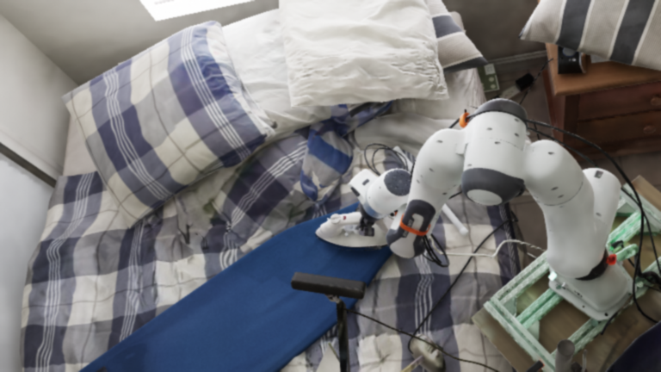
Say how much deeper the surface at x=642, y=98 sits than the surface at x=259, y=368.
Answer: 0.32 metres
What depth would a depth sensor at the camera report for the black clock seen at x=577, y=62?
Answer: 2.26 metres
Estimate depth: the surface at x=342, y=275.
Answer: 2.16 metres
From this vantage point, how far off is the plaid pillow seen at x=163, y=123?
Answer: 2.18 metres
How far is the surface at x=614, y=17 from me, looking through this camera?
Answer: 2.14 metres
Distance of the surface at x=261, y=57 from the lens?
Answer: 2.34 metres
